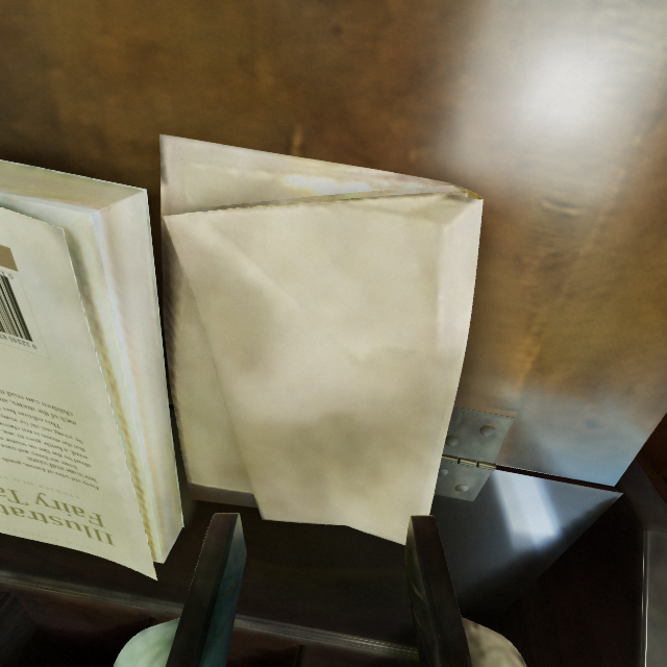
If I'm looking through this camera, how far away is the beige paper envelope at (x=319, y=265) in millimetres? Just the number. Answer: 121
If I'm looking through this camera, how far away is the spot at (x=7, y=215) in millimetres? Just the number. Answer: 95
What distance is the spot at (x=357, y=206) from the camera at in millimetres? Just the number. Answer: 110
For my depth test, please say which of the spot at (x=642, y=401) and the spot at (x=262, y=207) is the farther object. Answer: spot at (x=642, y=401)
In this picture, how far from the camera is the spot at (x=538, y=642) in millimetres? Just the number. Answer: 214
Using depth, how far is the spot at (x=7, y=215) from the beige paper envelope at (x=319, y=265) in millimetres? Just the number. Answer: 81
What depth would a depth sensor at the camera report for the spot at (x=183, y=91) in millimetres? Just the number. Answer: 119
